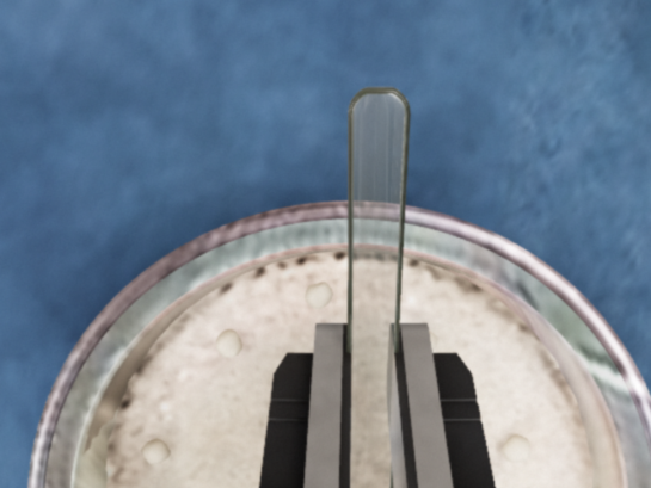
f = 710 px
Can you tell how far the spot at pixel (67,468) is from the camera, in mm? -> The depth is 151 millimetres.
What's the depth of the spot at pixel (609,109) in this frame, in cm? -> 18 centimetres or so.
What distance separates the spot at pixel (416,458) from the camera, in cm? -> It's 11 centimetres away.
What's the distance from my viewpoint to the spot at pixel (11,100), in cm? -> The depth is 18 centimetres.
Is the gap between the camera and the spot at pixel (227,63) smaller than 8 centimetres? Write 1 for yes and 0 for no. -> 0
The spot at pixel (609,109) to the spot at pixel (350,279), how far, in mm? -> I get 101 millimetres.
